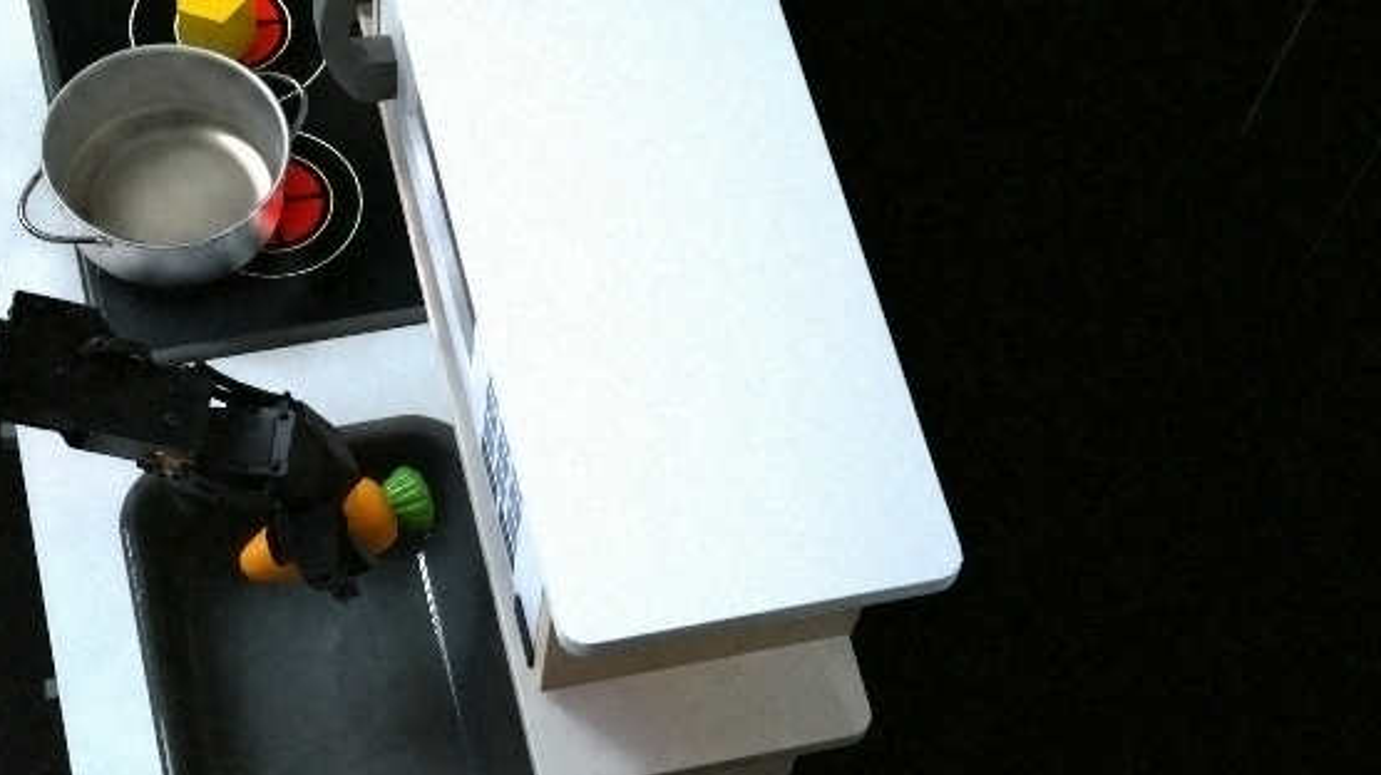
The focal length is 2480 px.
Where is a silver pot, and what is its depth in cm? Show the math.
Pixel: (175, 150)
Edge pixels: (42, 127), (282, 200)
Span in pixels = √((282 − 42)² + (200 − 127)²) = 251 px
Physical span ≈ 12.2 cm
Depth = focal length × physical span ÷ span in pixels = 2480 × 12.2 ÷ 251 = 120.5 cm
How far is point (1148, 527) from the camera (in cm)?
185.6
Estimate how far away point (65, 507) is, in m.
1.185
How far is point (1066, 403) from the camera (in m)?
1.897
